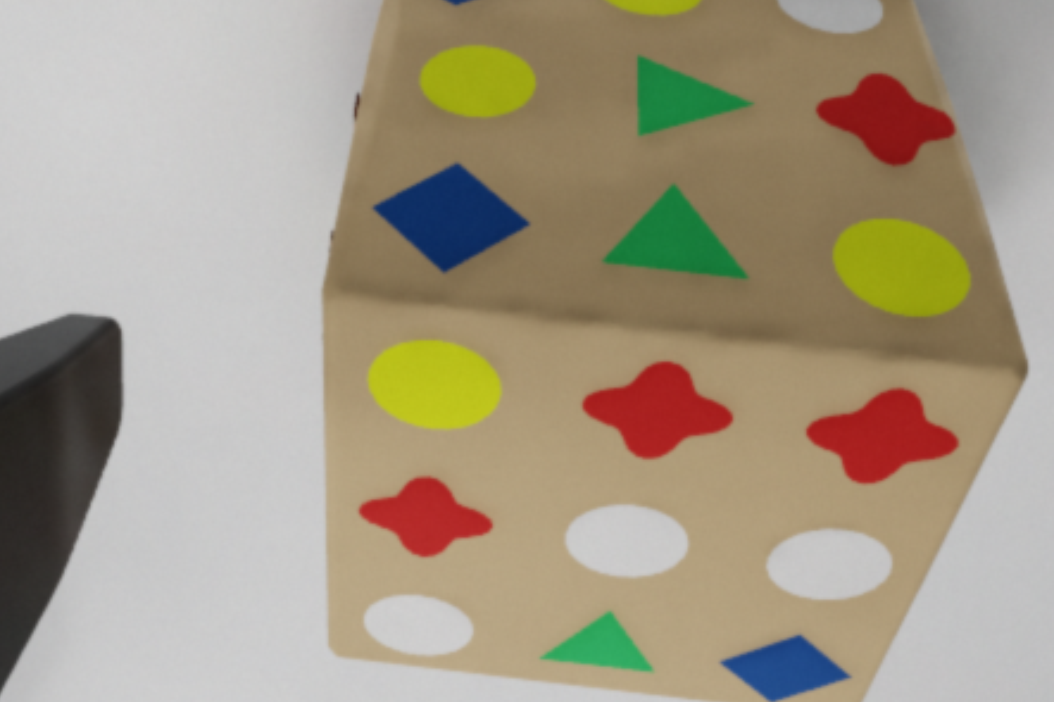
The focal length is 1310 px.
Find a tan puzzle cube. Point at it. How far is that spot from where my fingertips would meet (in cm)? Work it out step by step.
Where the fingertips would meet: at (626, 433), depth ≈ 11.0 cm
Tan puzzle cube: at (717, 377), depth ≈ 10.4 cm
Forward = object depth - fingertip depth = 10.4 - 11.0 = -0.6 cm
Right of the fingertips ≈ 0.7 cm
Down from the fingertips ≈ -0.6 cm
Straight-line distance = √(forward² + right² + down²) = √((-0.6)² + 0.7² + (-0.6)²) = 1.1 cm
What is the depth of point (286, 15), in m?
0.15
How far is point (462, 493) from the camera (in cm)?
11.7
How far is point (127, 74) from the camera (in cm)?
16.1
